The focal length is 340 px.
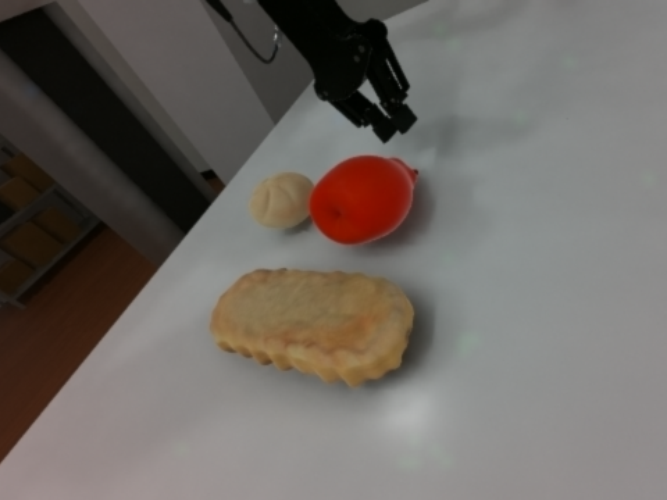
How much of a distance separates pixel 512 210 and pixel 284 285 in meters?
0.16

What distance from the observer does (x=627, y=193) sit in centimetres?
19.9

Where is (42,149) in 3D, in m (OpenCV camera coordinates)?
(-0.488, -0.169, 0.596)

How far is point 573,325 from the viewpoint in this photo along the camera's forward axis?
0.16 meters

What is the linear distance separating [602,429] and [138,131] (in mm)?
754

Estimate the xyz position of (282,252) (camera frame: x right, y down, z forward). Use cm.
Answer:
(-4.7, 0.2, 32.2)

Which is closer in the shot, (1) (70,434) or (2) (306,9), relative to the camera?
(2) (306,9)

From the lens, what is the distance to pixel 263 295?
0.763 feet

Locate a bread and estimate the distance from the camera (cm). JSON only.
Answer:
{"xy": [260, 317], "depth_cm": 21.8}

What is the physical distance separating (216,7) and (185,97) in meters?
1.57

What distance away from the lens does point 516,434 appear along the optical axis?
144 millimetres

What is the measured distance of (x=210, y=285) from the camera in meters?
0.34

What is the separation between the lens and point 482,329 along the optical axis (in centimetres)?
18.2

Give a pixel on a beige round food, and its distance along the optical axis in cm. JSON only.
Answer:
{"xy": [266, 209], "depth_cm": 30.9}

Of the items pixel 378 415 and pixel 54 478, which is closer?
pixel 378 415

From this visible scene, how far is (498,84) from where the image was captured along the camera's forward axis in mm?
361

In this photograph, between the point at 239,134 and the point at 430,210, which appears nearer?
the point at 430,210

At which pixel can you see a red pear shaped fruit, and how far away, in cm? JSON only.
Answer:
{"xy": [366, 195], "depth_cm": 22.4}

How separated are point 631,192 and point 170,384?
0.34m

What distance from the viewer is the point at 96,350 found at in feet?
1.14
